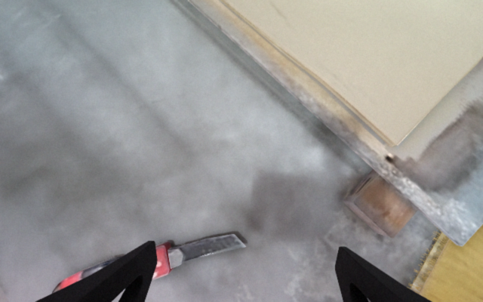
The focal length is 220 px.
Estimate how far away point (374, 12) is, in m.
0.249
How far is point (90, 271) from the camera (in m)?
0.253
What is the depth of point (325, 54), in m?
0.245
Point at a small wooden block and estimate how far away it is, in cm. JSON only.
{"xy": [367, 198], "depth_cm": 23.4}
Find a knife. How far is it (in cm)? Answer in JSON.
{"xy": [183, 254], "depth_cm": 25.6}
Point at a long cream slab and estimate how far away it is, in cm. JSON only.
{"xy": [332, 90], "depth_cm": 24.6}
